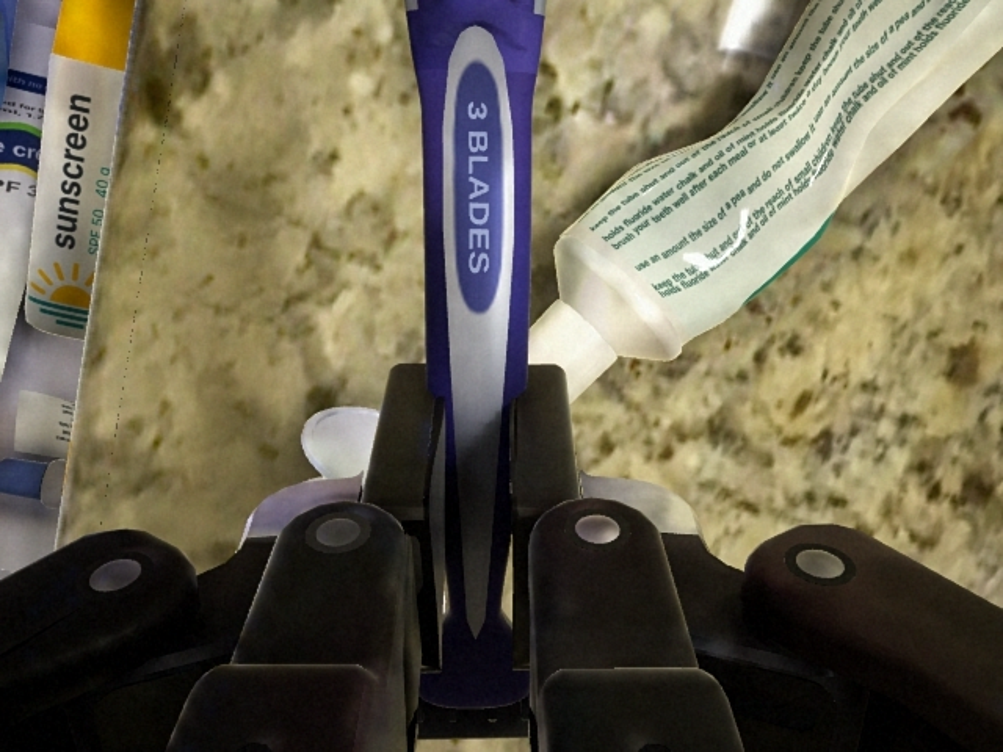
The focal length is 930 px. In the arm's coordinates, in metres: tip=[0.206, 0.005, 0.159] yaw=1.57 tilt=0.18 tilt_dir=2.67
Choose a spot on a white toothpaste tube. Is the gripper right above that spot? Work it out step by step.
White toothpaste tube: pixel (693, 213)
Spot straight below the gripper: (456, 298)
Offset right in the picture ≈ 0.047 m
Offset up in the picture ≈ 0.022 m
Picture right, in the arm's axes = (cos(yaw), sin(yaw)) = (cos(1.57), sin(1.57)) = (0.001, 1.000)
Picture up, in the arm's axes = (-sin(yaw), cos(yaw)) = (-1.000, 0.001)
Move = offset right * picture right + offset up * picture up = 0.047 * (0.001, 1.000) + 0.022 * (-1.000, 0.001) = (-0.022, 0.047) m
Target = tip + move = (0.206, 0.005) + (-0.022, 0.047) = (0.184, 0.052) m
Length of the move = sqrt((-0.022)^2 + 0.047^2) = 0.052 m
Lined up (within 0.02 m)? 0.052 >= 0.02, so no
